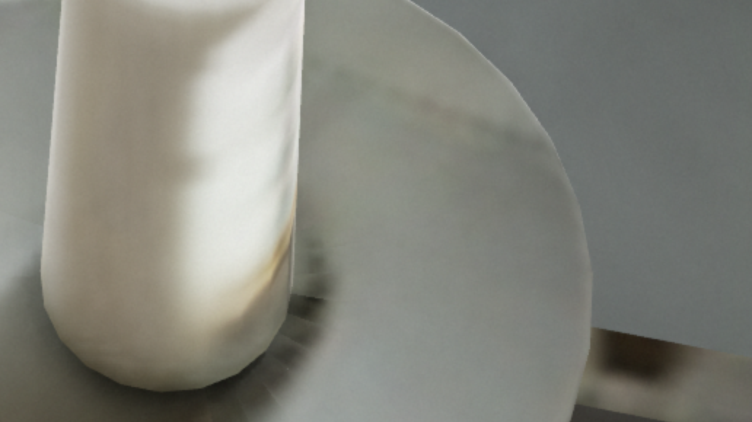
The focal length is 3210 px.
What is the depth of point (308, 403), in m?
0.455
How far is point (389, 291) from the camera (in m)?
0.465
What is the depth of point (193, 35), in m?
0.381
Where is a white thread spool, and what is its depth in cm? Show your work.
Pixel: (179, 47)
Edge pixels: (54, 101), (299, 117)
Size in the image = sqrt((299 - 54)^2 + (117 - 101)^2) = 246 px
Real size: about 3.2 cm
Depth = focal length * real size / size in the image = 3210 * 3.2 / 246 = 41.8 cm
